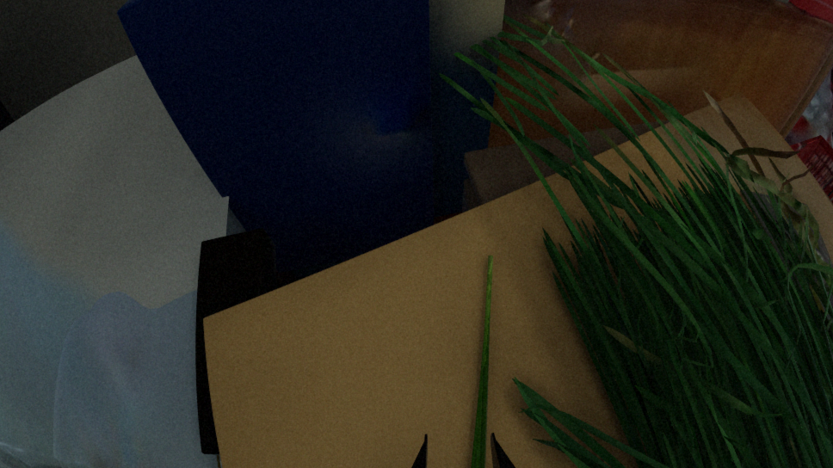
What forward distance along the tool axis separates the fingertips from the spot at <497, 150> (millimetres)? ~256 mm
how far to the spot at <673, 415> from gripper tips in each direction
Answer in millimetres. right by 114 mm, down by 37 mm and forward by 29 mm
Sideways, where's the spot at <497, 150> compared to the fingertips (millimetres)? right by 48 mm
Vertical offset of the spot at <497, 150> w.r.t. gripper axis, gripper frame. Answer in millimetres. up by 81 mm
